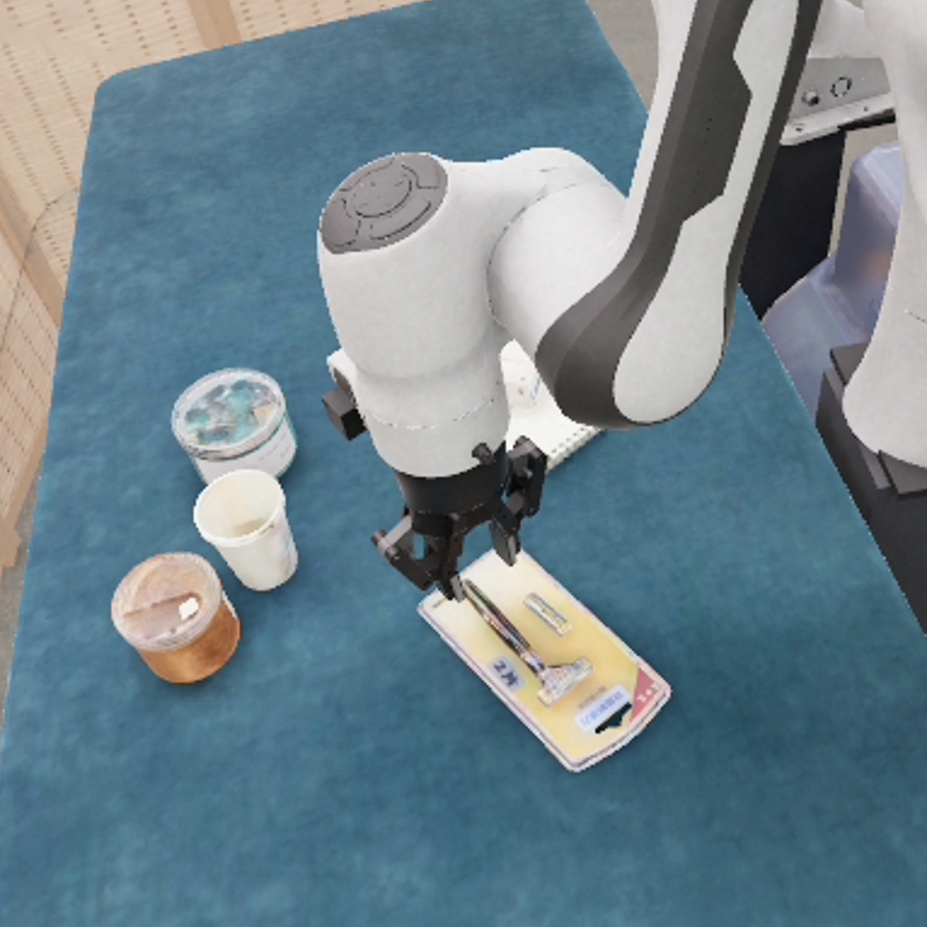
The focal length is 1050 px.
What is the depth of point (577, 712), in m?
0.766
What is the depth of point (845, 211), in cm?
113.4
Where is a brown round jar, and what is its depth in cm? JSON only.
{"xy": [189, 661], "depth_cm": 82.1}
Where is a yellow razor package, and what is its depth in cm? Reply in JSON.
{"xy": [524, 645], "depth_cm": 79.4}
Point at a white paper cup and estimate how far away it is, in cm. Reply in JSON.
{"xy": [240, 526], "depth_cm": 90.3}
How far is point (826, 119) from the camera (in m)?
1.161
